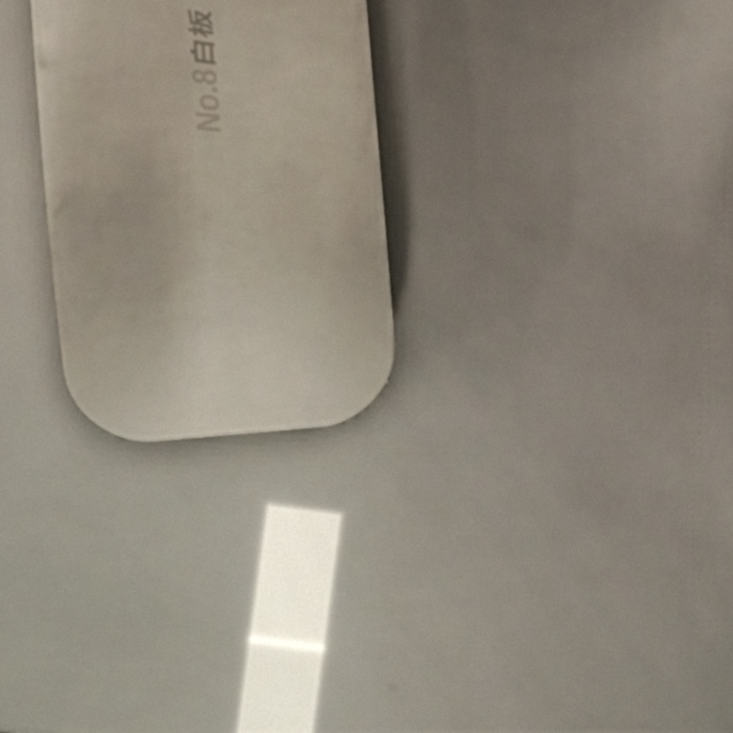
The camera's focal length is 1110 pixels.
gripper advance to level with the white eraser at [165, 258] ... 6.5 centimetres
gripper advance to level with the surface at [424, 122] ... 10.6 centimetres
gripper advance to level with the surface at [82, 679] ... 4.9 centimetres
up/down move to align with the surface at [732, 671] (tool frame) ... Down 10.8 centimetres
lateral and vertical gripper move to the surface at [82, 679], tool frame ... Left 6.6 centimetres, then down 10.8 centimetres
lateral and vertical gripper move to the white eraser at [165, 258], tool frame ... Left 4.4 centimetres, then down 2.1 centimetres
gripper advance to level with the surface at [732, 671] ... 5.2 centimetres
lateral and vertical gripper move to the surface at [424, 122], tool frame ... Right 0.2 centimetres, then down 1.1 centimetres
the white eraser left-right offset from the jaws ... Left 4.4 centimetres
